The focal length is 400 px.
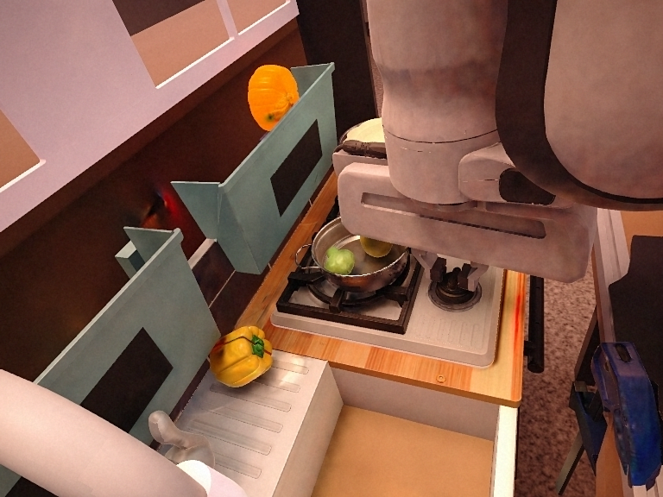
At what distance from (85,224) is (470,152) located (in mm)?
384

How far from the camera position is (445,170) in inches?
9.71

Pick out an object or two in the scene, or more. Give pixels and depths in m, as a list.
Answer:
- yellow bell pepper [250, 331]: 0.361 m
- black bar [538, 331]: 0.407 m

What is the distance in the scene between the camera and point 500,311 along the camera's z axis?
370 mm

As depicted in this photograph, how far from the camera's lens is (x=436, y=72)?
0.687 ft

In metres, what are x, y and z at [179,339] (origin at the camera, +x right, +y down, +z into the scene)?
(-0.117, 0.070, 0.304)

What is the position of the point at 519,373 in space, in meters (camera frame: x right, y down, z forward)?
(0.153, 0.102, 0.323)

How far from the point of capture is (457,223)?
0.302 meters

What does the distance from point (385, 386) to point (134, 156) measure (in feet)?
1.233

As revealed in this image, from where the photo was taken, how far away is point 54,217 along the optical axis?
1.263 feet

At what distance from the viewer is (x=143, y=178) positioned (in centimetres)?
47.4

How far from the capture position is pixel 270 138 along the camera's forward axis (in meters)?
0.367

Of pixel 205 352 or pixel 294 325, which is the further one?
pixel 294 325

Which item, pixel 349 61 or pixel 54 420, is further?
pixel 349 61

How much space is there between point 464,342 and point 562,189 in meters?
0.218

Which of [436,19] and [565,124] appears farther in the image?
[436,19]

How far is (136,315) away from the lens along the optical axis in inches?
10.30

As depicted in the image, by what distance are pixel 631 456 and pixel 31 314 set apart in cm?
48.4
